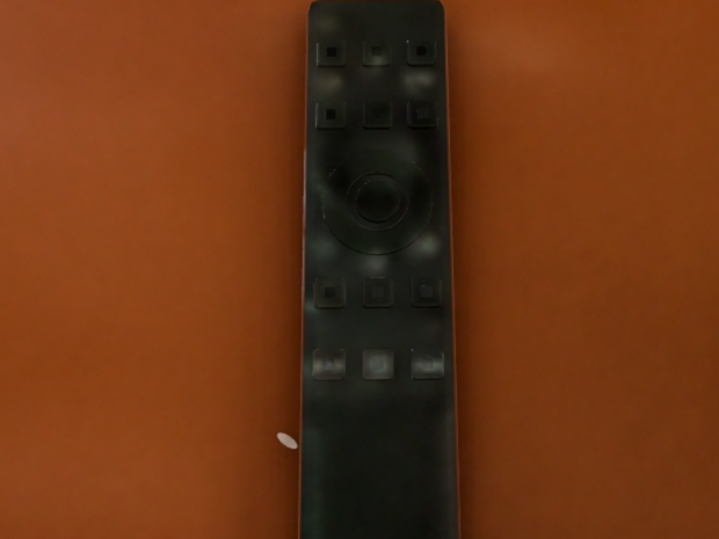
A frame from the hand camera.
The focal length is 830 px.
[INFO] estimated depth of the surface at 328,351: 17.9 centimetres
[INFO] the black remote control near 382,290 ↔ the surface at 372,266 distance: 0.6 centimetres
[INFO] range to the black remote control near 382,290: 18.2 centimetres
[INFO] the surface at 362,304 distance from viewpoint: 18.2 centimetres
[INFO] depth reading for the surface at 385,456: 17.3 centimetres
[INFO] direct distance the surface at 415,480–the surface at 328,351: 3.3 centimetres
[INFO] the surface at 415,480 camera distance: 17.2 centimetres
